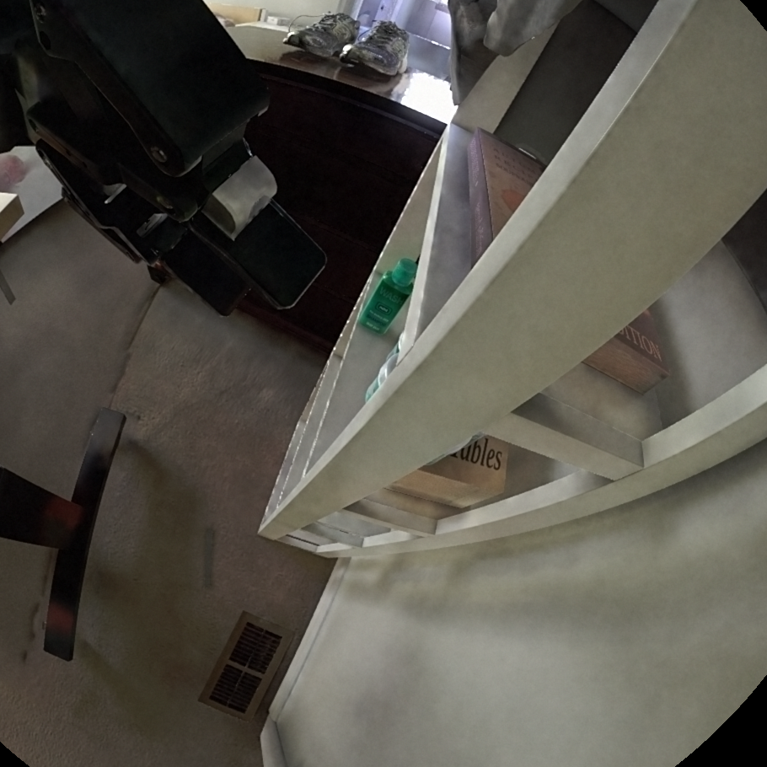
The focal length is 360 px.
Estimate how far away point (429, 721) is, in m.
0.20
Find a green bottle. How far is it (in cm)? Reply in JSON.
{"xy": [394, 296], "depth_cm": 37.9}
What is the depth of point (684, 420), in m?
0.12
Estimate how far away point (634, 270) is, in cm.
6.9
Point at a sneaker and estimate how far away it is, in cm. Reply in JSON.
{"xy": [388, 49], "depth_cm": 53.9}
